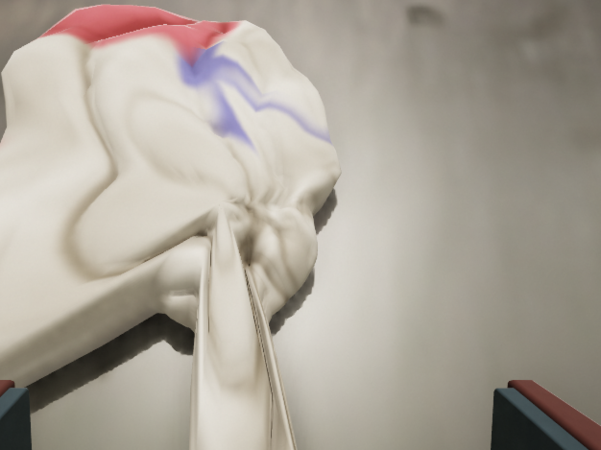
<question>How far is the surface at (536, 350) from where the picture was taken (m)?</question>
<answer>0.153 m.</answer>
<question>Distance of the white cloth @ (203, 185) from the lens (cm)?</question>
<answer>13.0 cm.</answer>
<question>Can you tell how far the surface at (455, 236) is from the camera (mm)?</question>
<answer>167 mm.</answer>
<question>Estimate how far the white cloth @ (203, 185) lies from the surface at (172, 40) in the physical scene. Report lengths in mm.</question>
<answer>65 mm.</answer>
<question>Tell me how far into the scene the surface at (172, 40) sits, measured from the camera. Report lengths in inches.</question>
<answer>6.4 in.</answer>
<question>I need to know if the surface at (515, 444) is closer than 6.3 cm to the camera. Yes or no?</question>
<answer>No.</answer>
